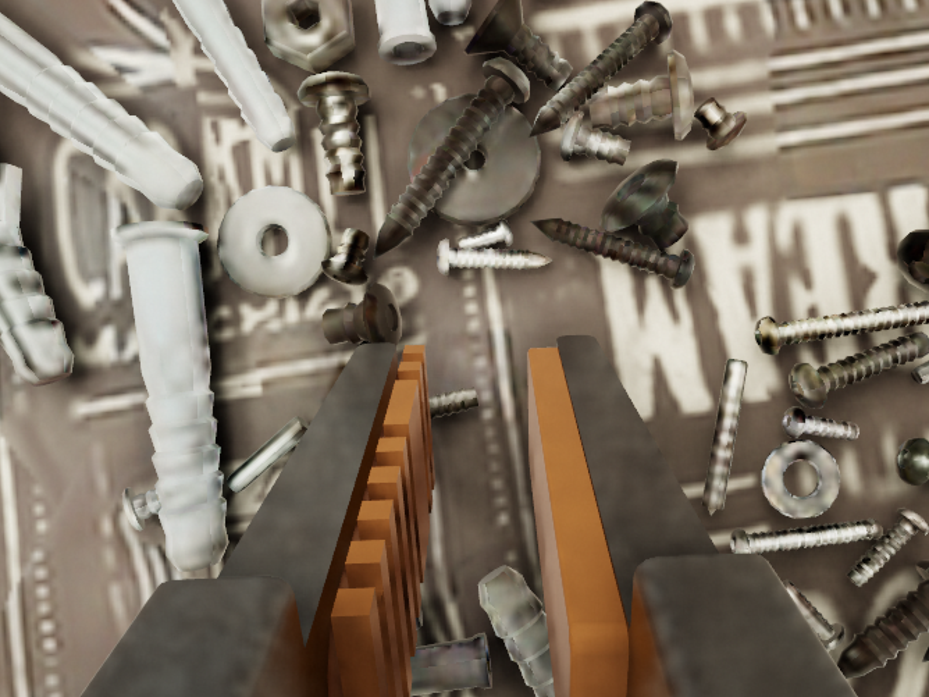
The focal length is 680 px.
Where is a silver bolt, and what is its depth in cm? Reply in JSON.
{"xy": [840, 532], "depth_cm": 8.1}
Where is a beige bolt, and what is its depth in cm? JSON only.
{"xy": [640, 107], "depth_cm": 8.1}
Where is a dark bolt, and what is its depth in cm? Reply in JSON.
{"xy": [655, 221], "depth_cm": 8.0}
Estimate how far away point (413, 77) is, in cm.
8.7
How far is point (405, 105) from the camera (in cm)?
8.7
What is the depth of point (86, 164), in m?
0.086
